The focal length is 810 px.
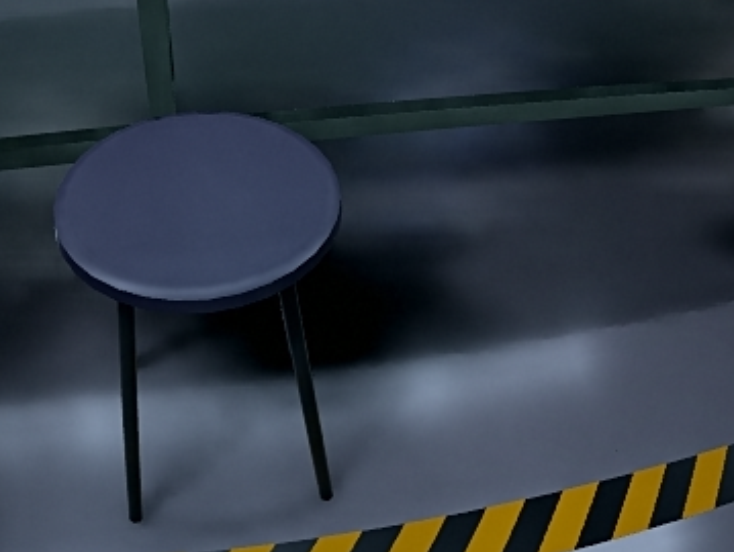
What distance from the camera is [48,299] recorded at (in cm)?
119.9

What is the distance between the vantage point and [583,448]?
1.082m

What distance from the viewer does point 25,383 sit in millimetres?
1086

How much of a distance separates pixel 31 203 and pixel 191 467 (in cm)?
61.5

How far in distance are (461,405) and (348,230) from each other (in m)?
0.385

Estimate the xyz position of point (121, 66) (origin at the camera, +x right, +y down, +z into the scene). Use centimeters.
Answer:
(-53.5, -45.3, 167.4)

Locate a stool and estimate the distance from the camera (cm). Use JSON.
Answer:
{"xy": [195, 205], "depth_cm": 74.7}

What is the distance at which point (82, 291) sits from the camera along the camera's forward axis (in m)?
1.217

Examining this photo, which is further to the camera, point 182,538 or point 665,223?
point 665,223

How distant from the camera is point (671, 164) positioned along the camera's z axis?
60.85 inches

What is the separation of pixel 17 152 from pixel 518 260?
825 millimetres

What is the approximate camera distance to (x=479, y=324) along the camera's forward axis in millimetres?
1231

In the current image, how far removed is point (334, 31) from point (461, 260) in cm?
77.1

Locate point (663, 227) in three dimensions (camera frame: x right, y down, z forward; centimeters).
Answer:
(53.8, -7.7, 141.0)

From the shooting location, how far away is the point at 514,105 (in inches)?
52.59

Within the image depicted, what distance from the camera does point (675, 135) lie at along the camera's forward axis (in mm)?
1617

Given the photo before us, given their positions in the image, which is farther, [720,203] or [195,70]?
[195,70]

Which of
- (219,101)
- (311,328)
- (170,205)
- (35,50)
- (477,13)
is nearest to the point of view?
(170,205)
